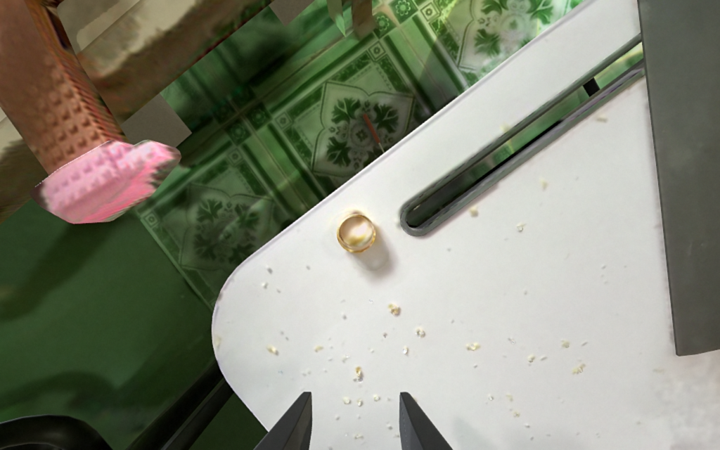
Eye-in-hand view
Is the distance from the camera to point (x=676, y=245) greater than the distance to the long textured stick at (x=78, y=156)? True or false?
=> True.
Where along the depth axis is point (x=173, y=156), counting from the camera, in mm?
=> Approximately 107mm.
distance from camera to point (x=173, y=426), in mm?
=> Approximately 215mm.
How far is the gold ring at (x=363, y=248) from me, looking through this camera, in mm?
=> Approximately 127mm.
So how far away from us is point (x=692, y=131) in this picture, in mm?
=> Approximately 123mm.
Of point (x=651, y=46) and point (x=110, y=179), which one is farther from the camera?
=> Point (x=651, y=46).
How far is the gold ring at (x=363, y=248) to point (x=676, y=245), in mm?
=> Approximately 186mm.
